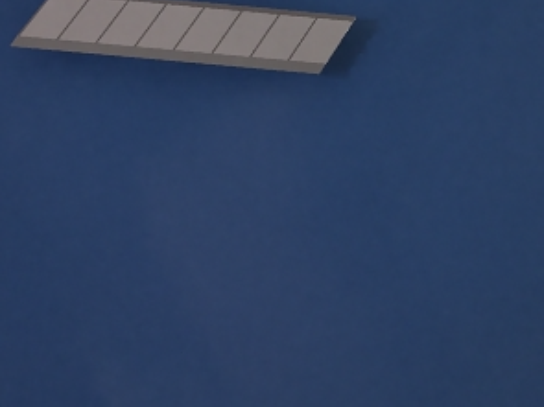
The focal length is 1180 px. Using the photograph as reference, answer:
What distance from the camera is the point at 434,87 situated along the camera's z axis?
156mm

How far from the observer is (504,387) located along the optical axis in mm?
141

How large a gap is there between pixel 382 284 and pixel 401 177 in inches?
0.58

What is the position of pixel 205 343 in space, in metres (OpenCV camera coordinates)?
(-0.008, 0.017, 0.140)

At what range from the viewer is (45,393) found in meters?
0.14

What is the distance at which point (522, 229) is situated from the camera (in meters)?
0.15

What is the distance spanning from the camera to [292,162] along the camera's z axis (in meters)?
0.15

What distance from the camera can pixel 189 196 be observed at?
14.7cm

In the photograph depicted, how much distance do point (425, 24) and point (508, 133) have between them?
1.9 cm

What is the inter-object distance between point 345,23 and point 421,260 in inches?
1.33

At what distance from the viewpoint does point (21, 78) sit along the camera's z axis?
152 mm

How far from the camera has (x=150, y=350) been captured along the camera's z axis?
0.14 meters

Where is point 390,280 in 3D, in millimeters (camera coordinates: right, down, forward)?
(15, 10, 145)

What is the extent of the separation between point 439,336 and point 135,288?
0.122ft
